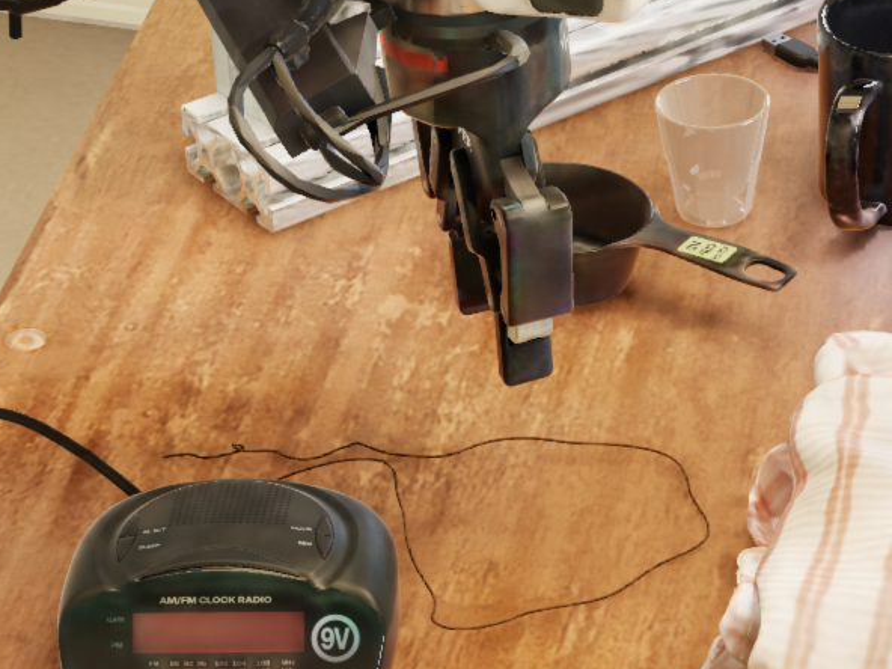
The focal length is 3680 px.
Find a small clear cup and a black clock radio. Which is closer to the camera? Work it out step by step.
Small clear cup: pixel (710, 172), depth ~ 172.3 cm
Black clock radio: pixel (154, 614), depth ~ 145.5 cm
Depths: 145.5 < 172.3
Closer: black clock radio
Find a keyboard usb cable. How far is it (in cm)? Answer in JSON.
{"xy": [793, 47], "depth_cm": 187.6}
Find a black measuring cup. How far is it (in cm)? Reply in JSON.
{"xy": [600, 241], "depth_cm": 173.7}
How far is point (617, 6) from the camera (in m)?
1.385
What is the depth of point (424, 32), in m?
1.425
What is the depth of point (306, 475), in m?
1.597
